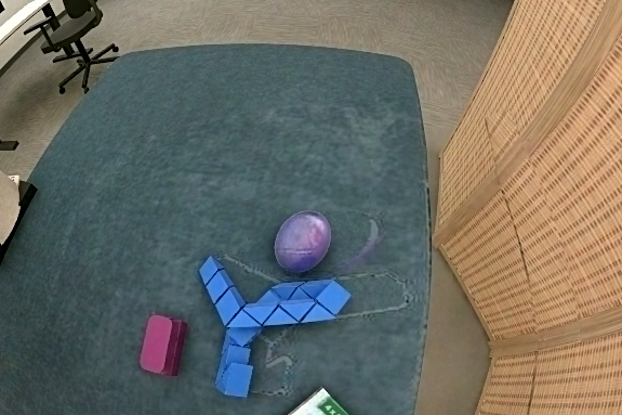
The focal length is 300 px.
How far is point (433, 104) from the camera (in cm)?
148.6
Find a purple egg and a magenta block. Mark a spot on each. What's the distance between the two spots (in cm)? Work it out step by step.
Purple egg: pixel (295, 237), depth ≈ 29.7 cm
Magenta block: pixel (160, 338), depth ≈ 27.2 cm
Difference across the image ≈ 17.2 cm
Depth difference = 29.7 - 27.2 = 2.5 cm
Total distance = sqrt(difference across the image^2 + depth difference^2) = sqrt(17.2^2 + 2.5^2) = 17.4 cm
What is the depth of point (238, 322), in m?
0.26
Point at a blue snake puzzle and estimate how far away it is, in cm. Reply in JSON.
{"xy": [250, 320], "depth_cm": 25.5}
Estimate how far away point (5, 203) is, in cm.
36.9
